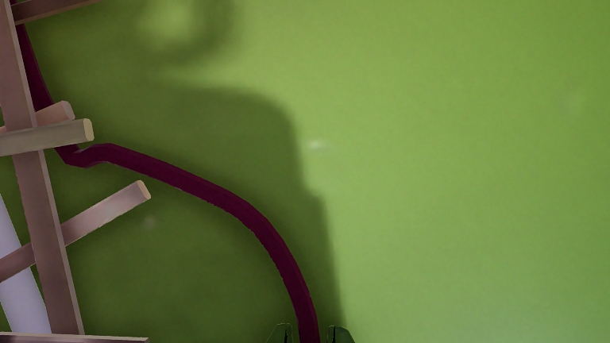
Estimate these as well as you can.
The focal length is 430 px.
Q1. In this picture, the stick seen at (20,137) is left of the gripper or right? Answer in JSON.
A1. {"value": "left"}

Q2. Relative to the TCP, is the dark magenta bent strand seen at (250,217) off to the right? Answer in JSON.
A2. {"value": false}

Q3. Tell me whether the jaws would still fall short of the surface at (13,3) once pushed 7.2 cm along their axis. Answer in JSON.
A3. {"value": false}

